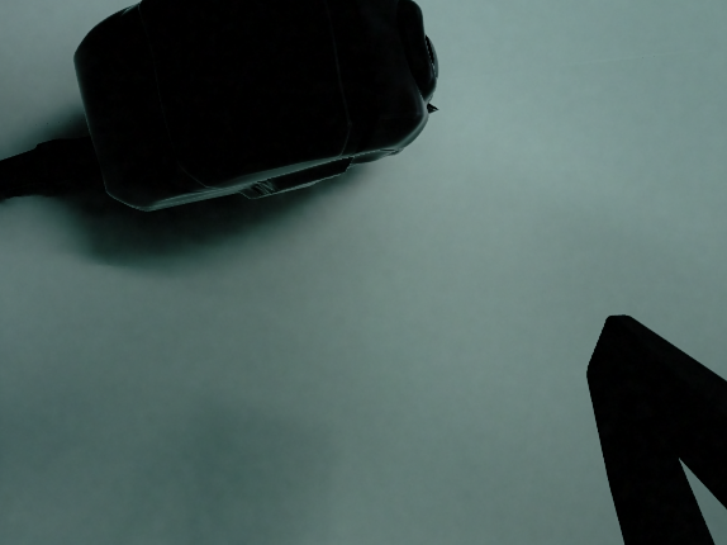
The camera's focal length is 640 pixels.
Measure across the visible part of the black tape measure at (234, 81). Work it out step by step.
Actual span ≈ 7.8 cm
Opposite edges: (86, 116), (427, 36)
Span in the image = sqrt((427 - 86)^2 + (116 - 36)^2) = 350 px
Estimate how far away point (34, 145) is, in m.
0.19
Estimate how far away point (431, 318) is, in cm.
23.0
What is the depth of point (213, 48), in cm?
12.2
